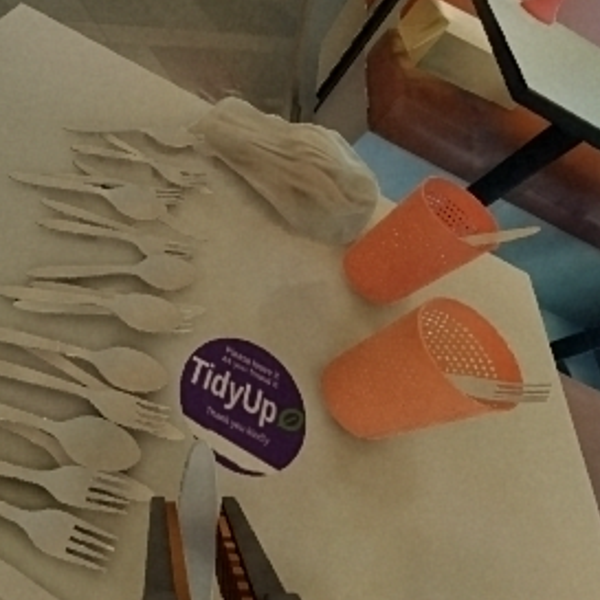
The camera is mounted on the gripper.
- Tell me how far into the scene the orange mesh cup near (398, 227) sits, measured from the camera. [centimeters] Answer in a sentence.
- It's about 47.0 cm away.
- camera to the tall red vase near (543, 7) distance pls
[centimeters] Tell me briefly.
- Somewhere near 130.4 cm.
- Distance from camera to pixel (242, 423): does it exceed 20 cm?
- yes
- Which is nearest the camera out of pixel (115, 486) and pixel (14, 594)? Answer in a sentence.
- Pixel (14, 594) is nearer.
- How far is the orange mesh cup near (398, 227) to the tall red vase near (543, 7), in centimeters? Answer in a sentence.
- That's roughly 110.6 cm.
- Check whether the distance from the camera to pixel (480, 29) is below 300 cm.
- yes
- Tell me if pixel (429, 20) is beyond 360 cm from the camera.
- no
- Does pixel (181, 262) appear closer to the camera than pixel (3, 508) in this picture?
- no
